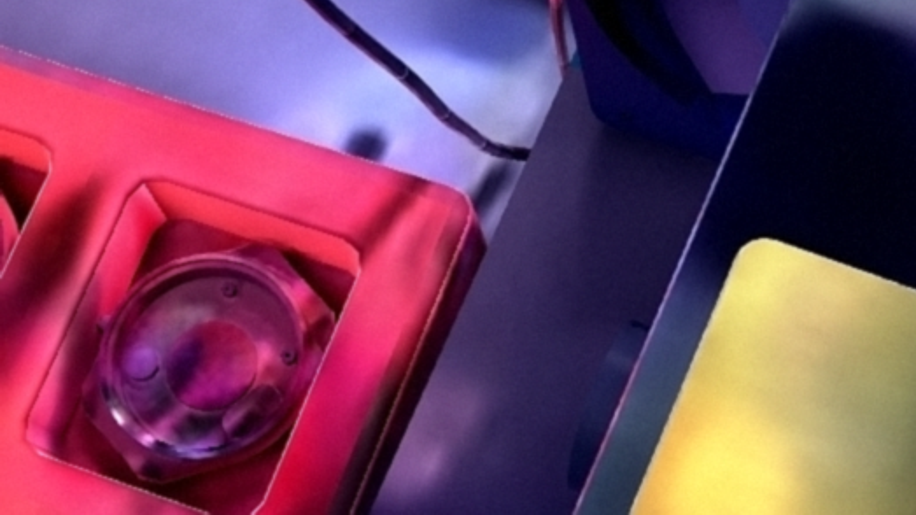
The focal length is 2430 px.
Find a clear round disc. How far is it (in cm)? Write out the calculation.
Pixel: (197, 326)
Edge pixels: (112, 446), (301, 276)
Size in pixels = √((301 - 112)² + (446 - 276)²) = 254 px
Physical size ≈ 5.4 cm
Depth = focal length × physical size / size in pixels = 2430 × 5.4 / 254 = 51.7 cm
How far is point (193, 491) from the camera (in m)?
0.518
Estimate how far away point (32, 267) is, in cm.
52.0
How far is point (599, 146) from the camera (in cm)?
45.2
